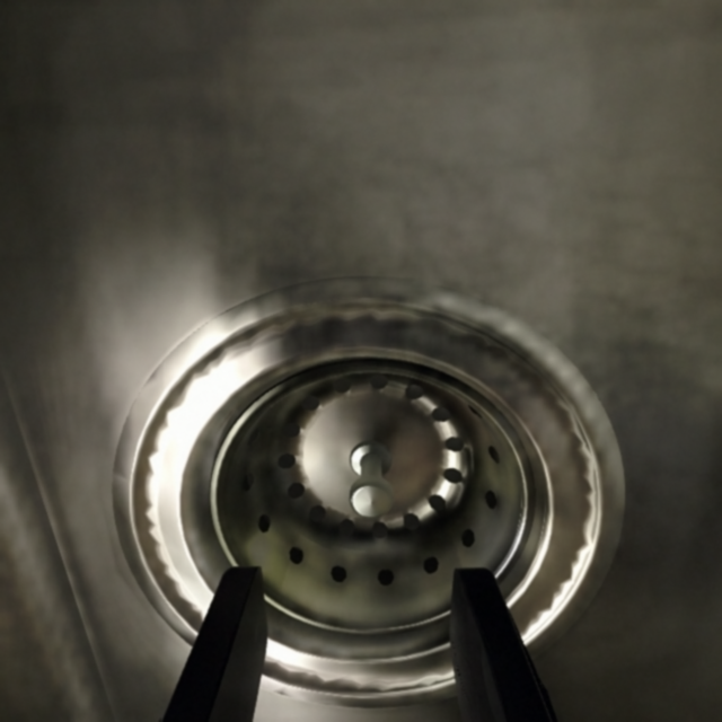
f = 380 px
How far left/right must the TCP travel to sit in line with the surface at column 524, row 457?
Answer:
Right by 4.0 centimetres
Tell me whether the jaws would still fall short of the sink drain strainer at pixel column 379, row 464 once pushed 9 centimetres along their axis.
Answer:
No
would 4.5 centimetres of forward travel leave the gripper short of the surface at column 368, row 619
Answer:
No
How far to the side of the end effector does the sink drain strainer at pixel column 379, row 464 lie?
Answer:
Right by 0.6 centimetres
Distance and direction, both horizontal and vertical, from the gripper's aim to the surface at column 368, row 619?
Answer:
Right by 0.3 centimetres, then down by 3.4 centimetres
In the gripper's frame of reference, is the sink drain strainer at pixel column 379, row 464 up or down from the jaws' axis, and how much?
Answer:
Up by 0.5 centimetres
Distance and direction, both horizontal and vertical, from the gripper's aim to the surface at column 290, row 26?
Answer:
Left by 1.1 centimetres, then up by 10.5 centimetres
